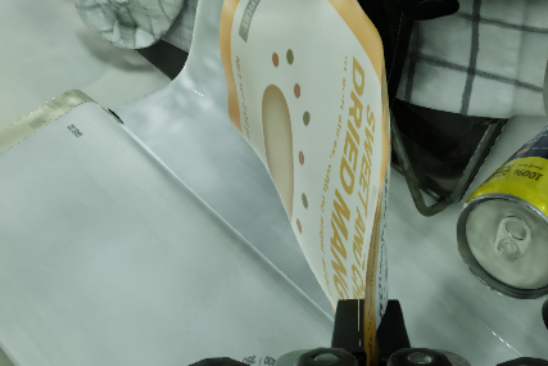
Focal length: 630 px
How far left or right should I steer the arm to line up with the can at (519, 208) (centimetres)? right: 6.8
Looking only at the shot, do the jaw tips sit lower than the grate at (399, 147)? yes
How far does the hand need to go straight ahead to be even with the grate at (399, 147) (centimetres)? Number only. 28.7
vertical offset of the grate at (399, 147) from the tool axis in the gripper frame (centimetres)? up: 2.8
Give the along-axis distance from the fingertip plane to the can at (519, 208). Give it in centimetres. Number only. 11.0
